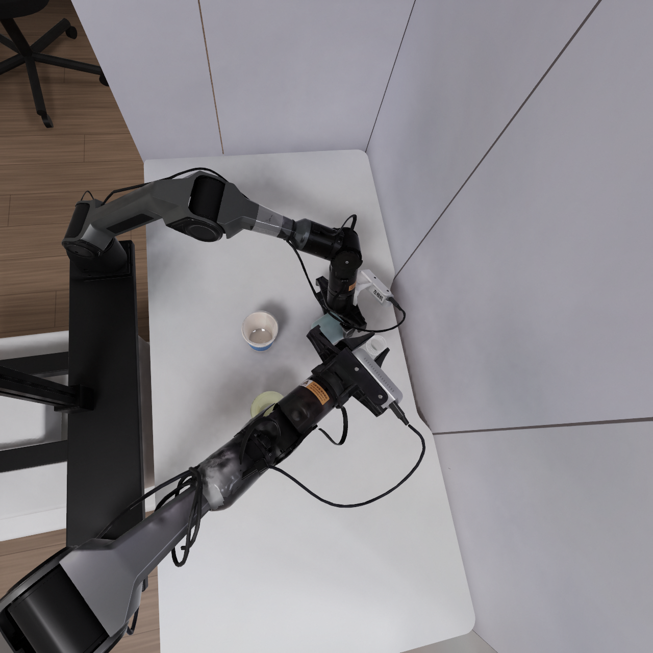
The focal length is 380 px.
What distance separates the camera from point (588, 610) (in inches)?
19.17

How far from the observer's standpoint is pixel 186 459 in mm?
799

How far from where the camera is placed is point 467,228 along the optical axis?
65.3 cm

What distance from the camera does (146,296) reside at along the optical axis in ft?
5.42

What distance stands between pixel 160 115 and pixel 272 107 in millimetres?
257

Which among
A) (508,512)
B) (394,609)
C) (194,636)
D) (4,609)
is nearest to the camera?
(4,609)

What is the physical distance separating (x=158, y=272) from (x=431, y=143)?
0.67m

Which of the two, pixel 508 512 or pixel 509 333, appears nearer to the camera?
pixel 509 333

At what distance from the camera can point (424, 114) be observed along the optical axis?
75.4cm

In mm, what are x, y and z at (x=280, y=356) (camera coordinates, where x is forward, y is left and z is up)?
(893, 107, -70)

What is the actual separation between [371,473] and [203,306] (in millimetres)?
543

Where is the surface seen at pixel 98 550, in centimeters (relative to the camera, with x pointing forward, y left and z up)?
(35.0, 20.9, -20.5)

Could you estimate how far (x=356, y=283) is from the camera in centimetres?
79.5

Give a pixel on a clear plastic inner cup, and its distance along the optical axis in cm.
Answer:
(258, 330), 89.8 cm

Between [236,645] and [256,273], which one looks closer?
[236,645]

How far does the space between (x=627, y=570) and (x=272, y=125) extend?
1.06 m

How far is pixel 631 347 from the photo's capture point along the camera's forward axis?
39.1cm

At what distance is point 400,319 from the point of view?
100.6cm
